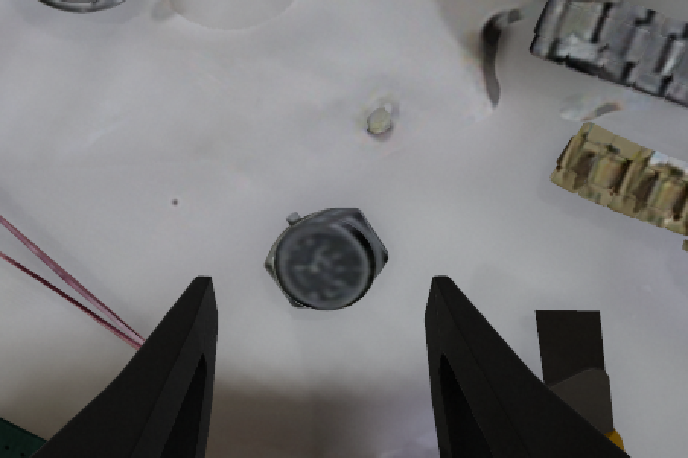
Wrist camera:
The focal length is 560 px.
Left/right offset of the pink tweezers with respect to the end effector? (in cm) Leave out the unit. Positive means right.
-5.0

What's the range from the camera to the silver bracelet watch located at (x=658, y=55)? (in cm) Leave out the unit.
12.4

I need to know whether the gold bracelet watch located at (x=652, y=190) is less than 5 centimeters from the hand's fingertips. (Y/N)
N

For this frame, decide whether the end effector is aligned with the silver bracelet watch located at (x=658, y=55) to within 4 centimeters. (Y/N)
N

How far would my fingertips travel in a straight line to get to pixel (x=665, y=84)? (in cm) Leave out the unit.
9.0

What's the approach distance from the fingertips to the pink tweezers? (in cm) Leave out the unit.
1.3

